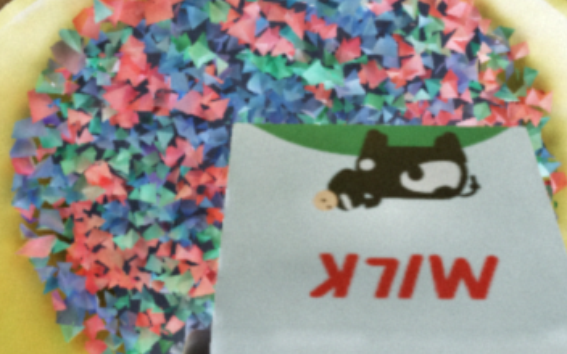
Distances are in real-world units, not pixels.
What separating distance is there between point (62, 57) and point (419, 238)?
0.398 ft

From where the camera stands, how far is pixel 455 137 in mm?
185

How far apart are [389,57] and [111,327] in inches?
4.25

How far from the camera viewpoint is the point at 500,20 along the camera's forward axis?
24.9 centimetres

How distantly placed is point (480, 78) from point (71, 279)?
11.9 centimetres

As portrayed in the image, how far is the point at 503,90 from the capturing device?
25.7 centimetres

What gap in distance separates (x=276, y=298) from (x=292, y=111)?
0.12 metres

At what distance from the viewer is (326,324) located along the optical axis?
5.74 inches

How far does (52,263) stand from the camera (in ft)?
0.97

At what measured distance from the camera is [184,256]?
283 millimetres

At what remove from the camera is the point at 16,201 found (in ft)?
0.90

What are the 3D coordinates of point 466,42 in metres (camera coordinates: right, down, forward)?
(0.043, -0.031, 0.251)

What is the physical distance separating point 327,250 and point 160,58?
0.12 meters

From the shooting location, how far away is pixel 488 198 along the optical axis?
0.557 feet

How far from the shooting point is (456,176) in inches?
6.89

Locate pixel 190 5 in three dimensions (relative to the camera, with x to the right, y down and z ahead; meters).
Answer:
(-0.021, -0.039, 0.247)

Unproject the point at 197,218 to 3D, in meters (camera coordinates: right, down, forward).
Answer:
(-0.022, 0.011, 0.281)
